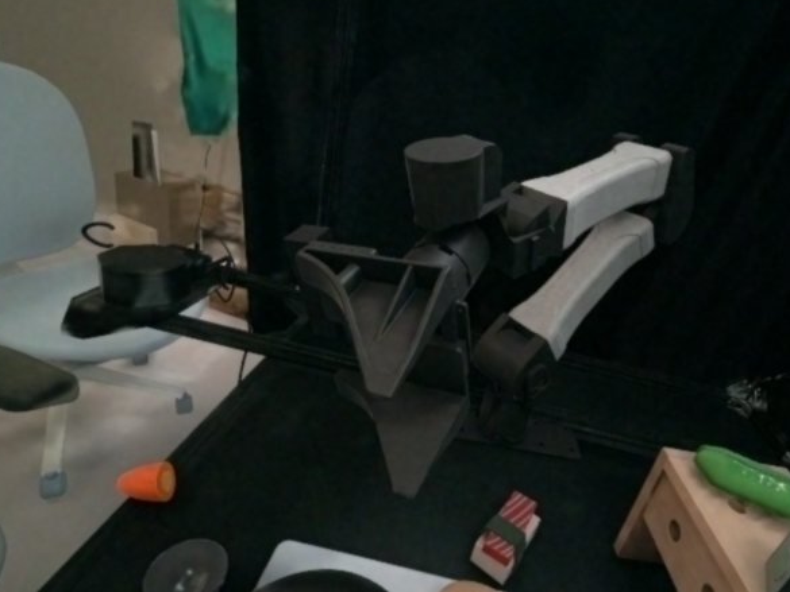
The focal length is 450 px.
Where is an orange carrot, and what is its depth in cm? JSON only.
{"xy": [154, 475], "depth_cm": 37.0}
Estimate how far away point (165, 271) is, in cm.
58.6
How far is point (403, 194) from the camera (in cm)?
69.1
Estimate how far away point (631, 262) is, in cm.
54.8
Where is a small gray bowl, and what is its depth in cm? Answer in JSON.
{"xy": [170, 576], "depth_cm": 32.5}
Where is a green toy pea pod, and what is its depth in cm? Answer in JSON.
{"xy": [752, 484], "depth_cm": 33.9}
